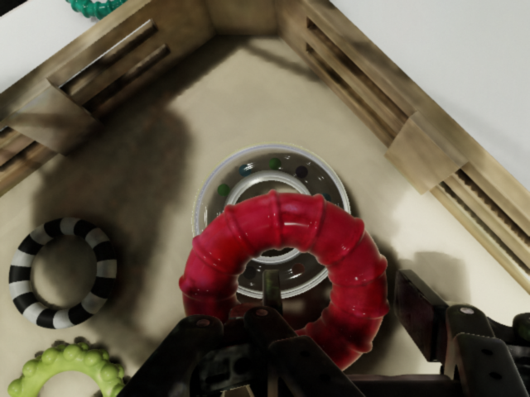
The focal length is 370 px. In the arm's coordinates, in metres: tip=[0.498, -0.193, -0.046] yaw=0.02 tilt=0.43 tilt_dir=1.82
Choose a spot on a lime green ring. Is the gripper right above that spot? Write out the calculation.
Lime green ring: pixel (59, 360)
Where the gripper would land: (332, 286)
Error right in the image: about -0.140 m
Error up in the image: about -0.036 m
Image right, in the arm's axes = (cos(yaw), sin(yaw)) = (cos(0.02), sin(0.02)) = (1.000, 0.020)
Image up, in the arm's axes = (-sin(yaw), cos(yaw)) = (-0.020, 1.000)
Move = error right * image right + error up * image up = -0.140 * (1.000, 0.020) + (-0.036) * (-0.020, 1.000) = (-0.139, -0.039) m
Goal = tip + move = (0.498, -0.193) + (-0.139, -0.039) = (0.359, -0.232) m
Length of the move = sqrt((-0.139)^2 + (-0.039)^2) = 0.144 m
Lined up (within 0.02 m)? 0.144 >= 0.02, so no
